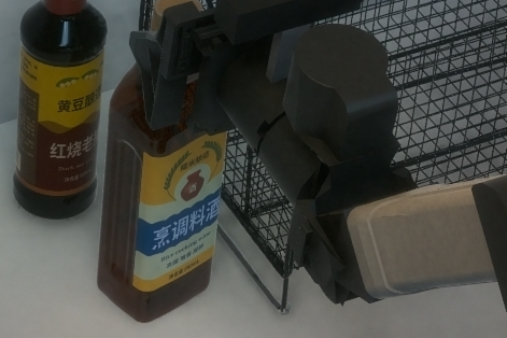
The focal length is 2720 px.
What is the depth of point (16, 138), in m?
2.007
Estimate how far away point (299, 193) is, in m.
1.658
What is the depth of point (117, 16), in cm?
209.9
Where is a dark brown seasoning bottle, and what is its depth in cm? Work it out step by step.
Pixel: (53, 46)
Edges: (18, 91), (101, 95)
Span in the image = √((101 - 18)² + (95 - 91)²) = 83 px
Real span ≈ 6.0 cm
Depth = focal length · real span / span in the image = 2720 · 6.0 / 83 = 196.6 cm
